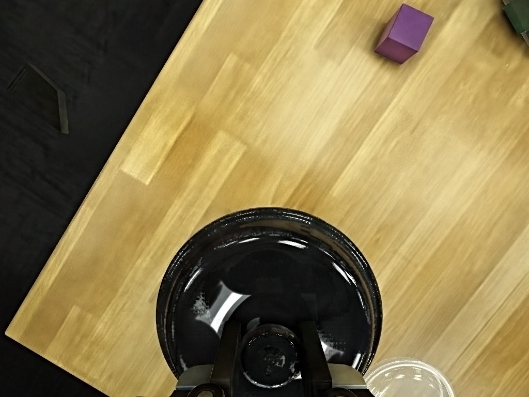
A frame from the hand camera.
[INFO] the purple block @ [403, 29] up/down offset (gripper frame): Up by 18 cm.
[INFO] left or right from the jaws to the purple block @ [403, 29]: Right.
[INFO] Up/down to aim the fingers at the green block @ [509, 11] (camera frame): Up.
